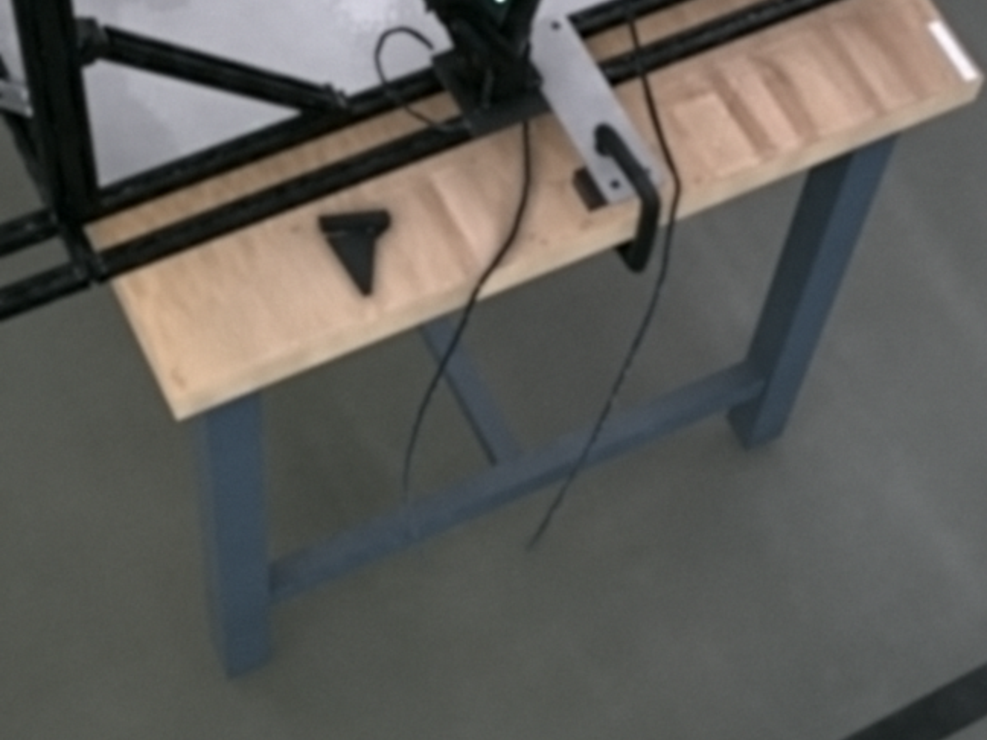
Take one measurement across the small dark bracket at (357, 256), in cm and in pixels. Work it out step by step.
Physical size ~ 7.1 cm
Opposite edges: (353, 211), (361, 295)
Size in the image = sqrt((361 - 353)**2 + (295 - 211)**2) = 84 px
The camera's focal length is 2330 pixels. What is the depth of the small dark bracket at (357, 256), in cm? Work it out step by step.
Distance = focal length * physical size / size in the image = 2330 * 7.1 / 84 = 196.9 cm
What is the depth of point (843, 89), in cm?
203.3
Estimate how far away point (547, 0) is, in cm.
204.7
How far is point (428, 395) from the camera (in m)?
2.016
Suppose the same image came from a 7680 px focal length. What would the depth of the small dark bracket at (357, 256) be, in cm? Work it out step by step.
Distance = focal length * physical size / size in the image = 7680 * 7.1 / 84 = 649.1 cm
